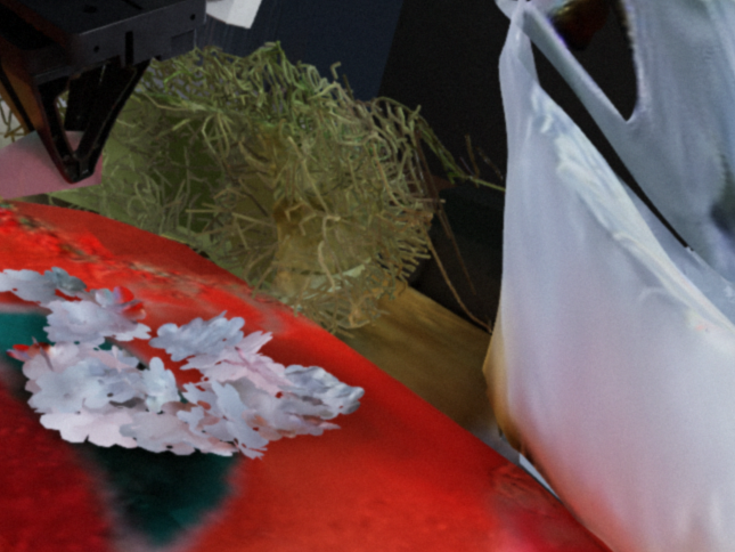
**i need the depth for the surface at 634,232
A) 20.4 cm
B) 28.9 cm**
B

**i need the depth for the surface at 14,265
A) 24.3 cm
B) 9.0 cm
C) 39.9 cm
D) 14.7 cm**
C

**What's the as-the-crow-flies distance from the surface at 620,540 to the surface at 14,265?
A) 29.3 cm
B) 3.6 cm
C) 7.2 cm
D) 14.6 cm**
A

